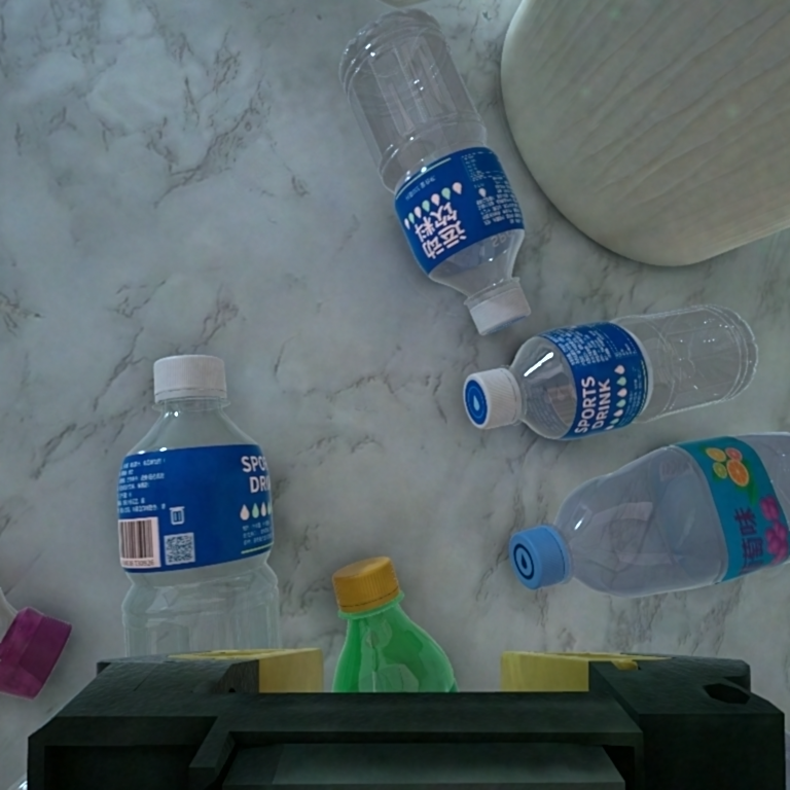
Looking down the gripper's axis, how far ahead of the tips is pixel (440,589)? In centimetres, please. To be level with pixel (440,589), the gripper must still advance 15.8 centimetres.
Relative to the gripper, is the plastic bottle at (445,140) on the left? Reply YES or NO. NO
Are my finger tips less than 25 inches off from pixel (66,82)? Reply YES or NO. YES
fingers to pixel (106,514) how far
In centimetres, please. Pixel (106,514) sits 18.5 centimetres from the gripper's fingertips.
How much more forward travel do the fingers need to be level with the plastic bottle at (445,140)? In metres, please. In the pointing direction, the distance still to close between the jaws and the plastic bottle at (445,140) is 0.130 metres.
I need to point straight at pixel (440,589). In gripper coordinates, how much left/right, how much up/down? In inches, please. Aligning the claw with pixel (440,589) in the tool frame takes 0.8 inches right and 1.3 inches down.
